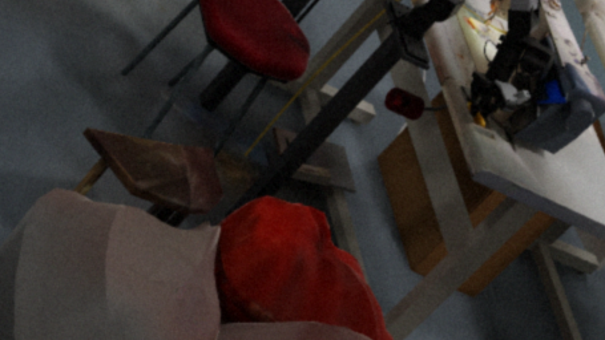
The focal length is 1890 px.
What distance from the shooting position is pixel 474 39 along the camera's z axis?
188.67 inches

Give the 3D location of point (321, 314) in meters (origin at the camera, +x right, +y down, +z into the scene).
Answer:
(0.043, 0.332, 4.355)

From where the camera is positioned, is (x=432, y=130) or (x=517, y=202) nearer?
(x=517, y=202)

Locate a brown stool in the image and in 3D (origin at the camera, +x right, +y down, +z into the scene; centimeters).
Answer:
[194,181], at (-24.8, 2.6, 435.0)

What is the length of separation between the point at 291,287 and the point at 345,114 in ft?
1.79

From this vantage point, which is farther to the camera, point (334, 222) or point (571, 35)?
point (334, 222)

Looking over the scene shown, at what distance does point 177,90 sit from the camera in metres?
4.77

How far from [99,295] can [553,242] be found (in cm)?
242.5

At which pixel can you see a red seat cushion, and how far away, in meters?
(232,23), 4.710 meters

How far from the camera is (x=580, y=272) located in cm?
606.4

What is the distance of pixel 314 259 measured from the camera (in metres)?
4.45

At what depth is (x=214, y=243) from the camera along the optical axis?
13.677 feet

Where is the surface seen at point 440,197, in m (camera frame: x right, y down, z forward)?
(0.363, 0.072, 4.959)

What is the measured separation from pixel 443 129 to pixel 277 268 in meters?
1.26

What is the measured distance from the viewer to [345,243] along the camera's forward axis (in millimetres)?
5142

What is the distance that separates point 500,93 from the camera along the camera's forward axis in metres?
4.42

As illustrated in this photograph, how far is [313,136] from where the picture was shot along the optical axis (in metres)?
4.72

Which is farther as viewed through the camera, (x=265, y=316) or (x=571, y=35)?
(x=571, y=35)

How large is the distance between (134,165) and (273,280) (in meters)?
0.42
